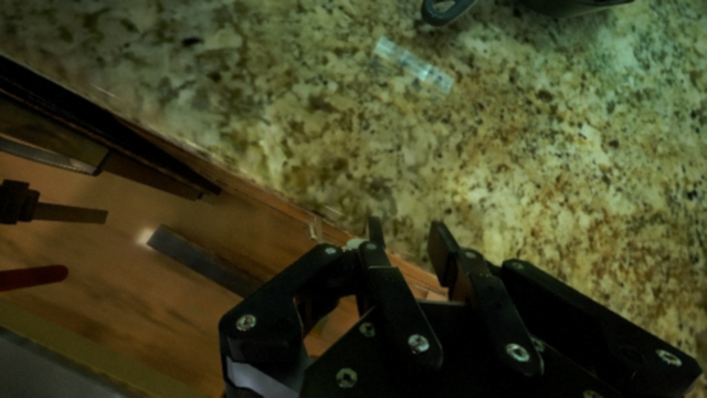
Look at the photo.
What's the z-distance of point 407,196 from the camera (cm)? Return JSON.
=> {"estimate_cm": 20.4}
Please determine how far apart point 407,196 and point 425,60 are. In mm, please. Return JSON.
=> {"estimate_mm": 115}
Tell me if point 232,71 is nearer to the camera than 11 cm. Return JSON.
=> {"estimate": false}
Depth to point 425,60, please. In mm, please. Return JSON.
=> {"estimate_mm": 225}
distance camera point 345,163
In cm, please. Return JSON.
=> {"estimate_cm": 19.9}
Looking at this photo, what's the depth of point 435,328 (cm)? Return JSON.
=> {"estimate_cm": 8.4}
